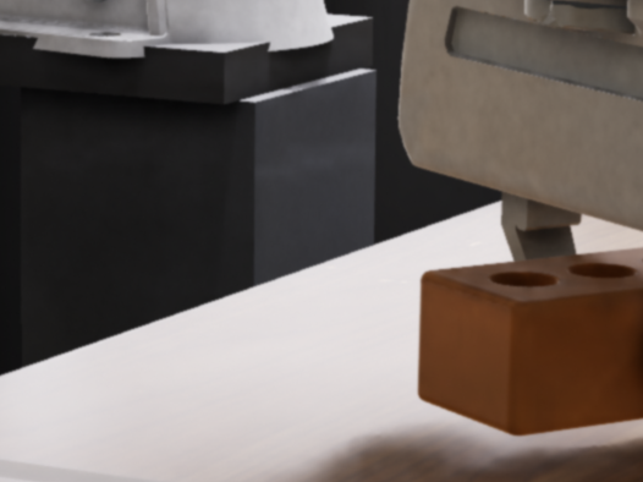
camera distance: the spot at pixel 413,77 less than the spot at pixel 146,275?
Yes.
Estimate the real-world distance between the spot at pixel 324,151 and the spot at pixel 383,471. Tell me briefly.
Best guess: 840mm.
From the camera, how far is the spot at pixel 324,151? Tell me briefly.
About 1907mm from the camera.
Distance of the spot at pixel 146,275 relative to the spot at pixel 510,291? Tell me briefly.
It's about 842mm.
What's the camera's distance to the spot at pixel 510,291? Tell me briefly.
Depth: 1047mm.
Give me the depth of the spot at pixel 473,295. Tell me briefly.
Depth: 1050mm.
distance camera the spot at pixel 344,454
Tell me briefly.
Depth: 1095mm.
